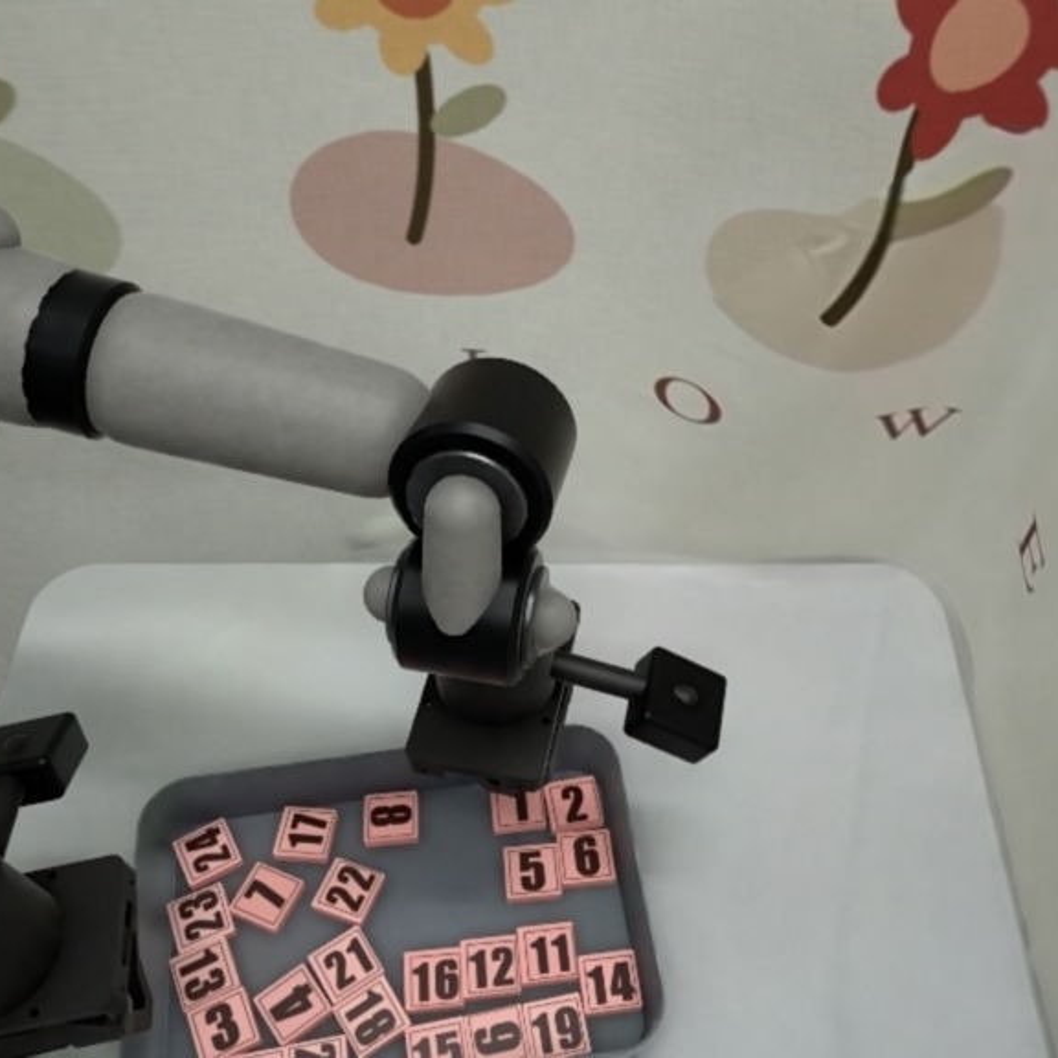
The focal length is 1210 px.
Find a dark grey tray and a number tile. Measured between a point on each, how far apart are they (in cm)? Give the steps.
Dark grey tray: pixel (447, 911), depth ≈ 66.2 cm
Number tile: pixel (195, 968), depth ≈ 63.5 cm
Difference in the image plane ≈ 13.0 cm
Depth difference = 66.2 - 63.5 = 2.7 cm
Total distance = √(difference in the image plane² + depth difference²) = √(13.0² + 2.7²) = 13.3 cm
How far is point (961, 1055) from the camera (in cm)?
62.5
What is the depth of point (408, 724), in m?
0.743
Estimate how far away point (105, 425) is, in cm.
46.1
